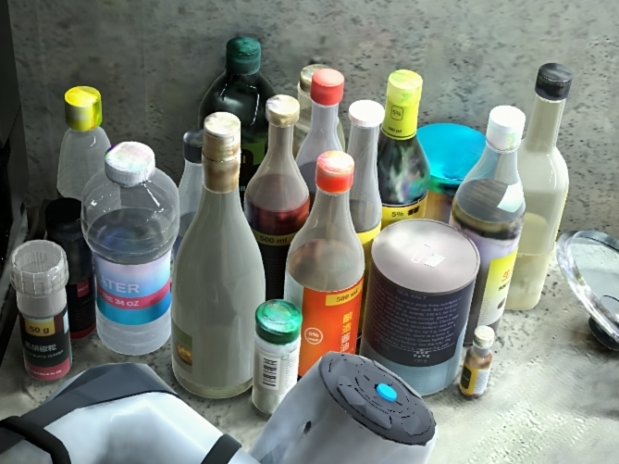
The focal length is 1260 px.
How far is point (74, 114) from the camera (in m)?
1.154
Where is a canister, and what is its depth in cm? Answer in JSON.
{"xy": [437, 256], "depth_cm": 112.1}
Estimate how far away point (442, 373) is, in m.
1.166
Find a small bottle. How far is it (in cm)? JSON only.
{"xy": [477, 372], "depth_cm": 115.2}
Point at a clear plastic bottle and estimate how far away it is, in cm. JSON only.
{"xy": [130, 232], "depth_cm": 107.8}
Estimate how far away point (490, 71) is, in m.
1.216
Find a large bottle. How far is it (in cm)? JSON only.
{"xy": [217, 342], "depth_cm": 110.4}
